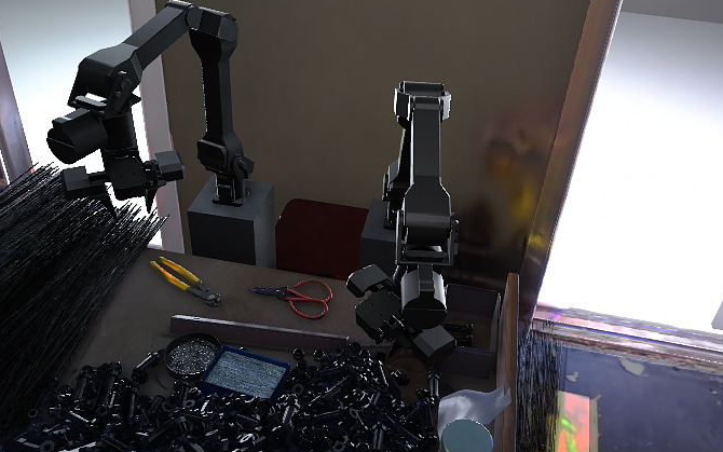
Which of the two, the surface at (114,251) or the long flat strip at (286,336), is further from the camera? Return JSON.
=> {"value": "surface at (114,251)"}
I'd like to know which is nearer the camera: the surface at (415,214) or the surface at (256,217). Return JSON.
=> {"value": "surface at (415,214)"}
Order the surface at (384,221) and the surface at (28,403) by distance to the camera: which is closest? Return JSON.
=> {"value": "surface at (28,403)"}
the depth at the surface at (26,352) in meters? Return JSON.
=> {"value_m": 0.996}
